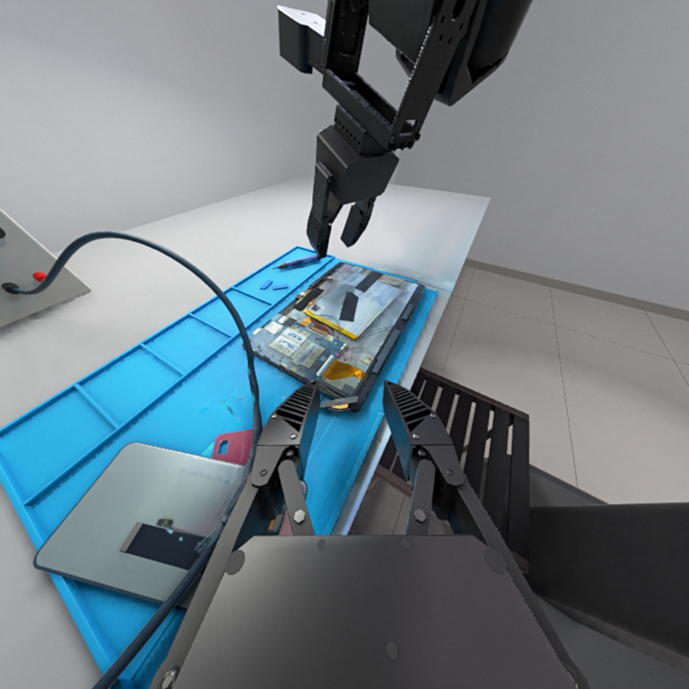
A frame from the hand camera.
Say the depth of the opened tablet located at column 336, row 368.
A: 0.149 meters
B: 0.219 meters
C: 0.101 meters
B
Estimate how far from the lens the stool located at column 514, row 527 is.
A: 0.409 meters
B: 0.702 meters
A
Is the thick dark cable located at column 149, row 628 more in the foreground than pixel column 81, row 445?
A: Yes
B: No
A
